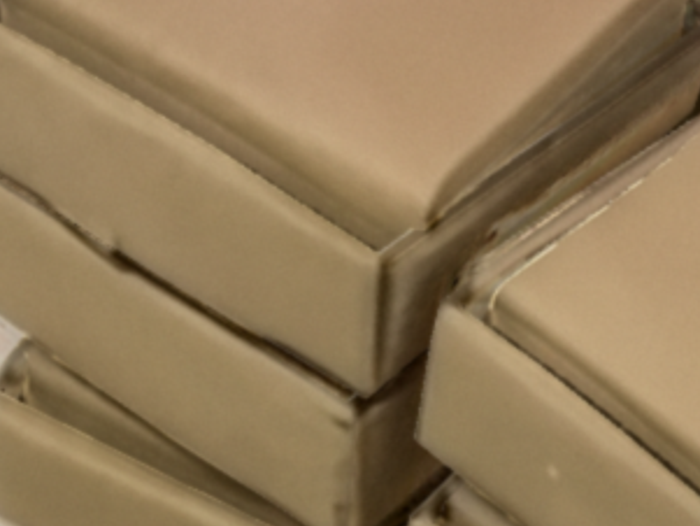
Quick one: depth of the spot at pixel <115, 50>? No need to be exact.
around 66 cm
camera to the spot at pixel <266, 441> distance pls
No need to be exact.
around 68 cm
Find the distance between the spot at pixel <161, 8> and the camera. No need to be exact.
around 66 cm
30 cm: is the spot at pixel <210, 499> farther than that from the camera?
yes
Estimate depth: the spot at pixel <633, 254>. No need to be exact.
around 64 cm
Camera-to-spot at pixel <656, 38> range? No need to be exact.
around 68 cm
How far are the spot at pixel <150, 36> and the spot at pixel <210, 499> from each other? No need to be exact.
around 8 cm
Estimate how far from the lens the spot at pixel <150, 36> is. No need to be exact.
around 66 cm
